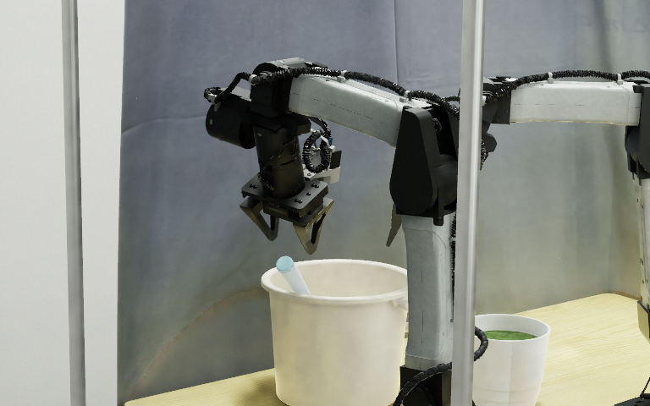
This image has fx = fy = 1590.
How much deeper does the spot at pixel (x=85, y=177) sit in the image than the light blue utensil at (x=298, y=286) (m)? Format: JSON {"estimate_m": 1.72}
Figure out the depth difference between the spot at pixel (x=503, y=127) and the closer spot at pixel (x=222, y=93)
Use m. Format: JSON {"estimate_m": 0.60}
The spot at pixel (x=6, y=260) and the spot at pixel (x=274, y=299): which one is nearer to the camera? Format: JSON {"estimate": "spot at pixel (x=274, y=299)"}
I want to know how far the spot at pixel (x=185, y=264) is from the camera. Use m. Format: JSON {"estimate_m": 2.34}
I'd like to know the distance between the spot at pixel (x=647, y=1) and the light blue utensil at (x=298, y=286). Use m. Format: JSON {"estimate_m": 0.90}
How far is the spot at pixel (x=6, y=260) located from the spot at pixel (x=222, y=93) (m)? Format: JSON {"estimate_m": 1.87}
